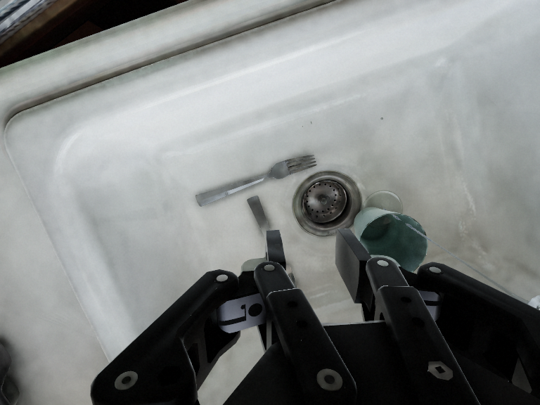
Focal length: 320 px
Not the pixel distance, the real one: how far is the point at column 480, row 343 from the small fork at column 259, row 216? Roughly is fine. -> 43 cm.
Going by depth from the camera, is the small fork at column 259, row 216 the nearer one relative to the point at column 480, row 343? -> No.
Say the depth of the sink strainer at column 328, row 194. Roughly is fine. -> 57 cm.
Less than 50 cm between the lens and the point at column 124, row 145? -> Yes.
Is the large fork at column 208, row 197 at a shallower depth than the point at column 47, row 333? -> No.
